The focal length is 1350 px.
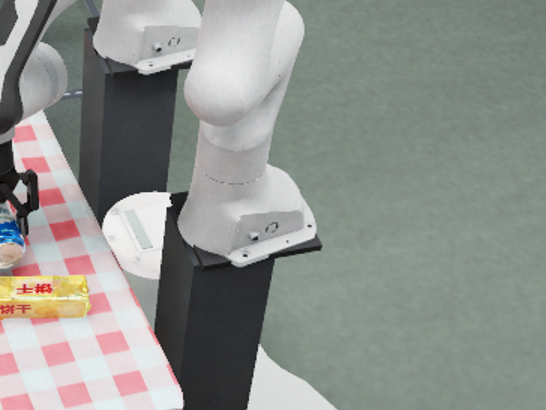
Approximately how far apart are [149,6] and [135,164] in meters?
0.356

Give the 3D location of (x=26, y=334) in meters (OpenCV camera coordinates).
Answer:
(-0.359, 0.187, 1.963)

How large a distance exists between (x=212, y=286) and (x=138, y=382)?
0.953 ft

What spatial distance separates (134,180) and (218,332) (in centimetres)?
51.0

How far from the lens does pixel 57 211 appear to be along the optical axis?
7.089 ft

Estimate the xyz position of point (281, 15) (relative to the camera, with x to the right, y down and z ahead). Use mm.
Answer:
(12, -274, 1969)

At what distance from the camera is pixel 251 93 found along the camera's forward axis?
6.163 feet

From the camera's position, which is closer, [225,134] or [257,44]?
[257,44]

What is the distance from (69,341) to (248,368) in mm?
474

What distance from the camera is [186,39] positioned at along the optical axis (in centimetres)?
248.6

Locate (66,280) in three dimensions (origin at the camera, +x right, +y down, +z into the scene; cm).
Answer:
(-30.4, 11.1, 199.2)

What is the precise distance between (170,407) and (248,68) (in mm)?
487

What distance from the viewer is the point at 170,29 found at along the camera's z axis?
2.448m

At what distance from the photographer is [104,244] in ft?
6.975

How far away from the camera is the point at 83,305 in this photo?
198.0cm

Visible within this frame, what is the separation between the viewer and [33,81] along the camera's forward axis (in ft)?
6.062

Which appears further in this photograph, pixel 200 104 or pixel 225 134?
pixel 225 134

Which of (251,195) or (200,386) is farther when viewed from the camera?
(200,386)

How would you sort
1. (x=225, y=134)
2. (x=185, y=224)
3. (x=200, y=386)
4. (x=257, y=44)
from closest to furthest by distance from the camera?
(x=257, y=44) < (x=225, y=134) < (x=185, y=224) < (x=200, y=386)

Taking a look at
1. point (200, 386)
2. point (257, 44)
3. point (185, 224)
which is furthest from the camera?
point (200, 386)

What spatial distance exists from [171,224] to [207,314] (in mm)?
159

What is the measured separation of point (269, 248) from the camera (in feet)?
7.052

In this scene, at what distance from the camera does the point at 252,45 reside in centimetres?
186.3
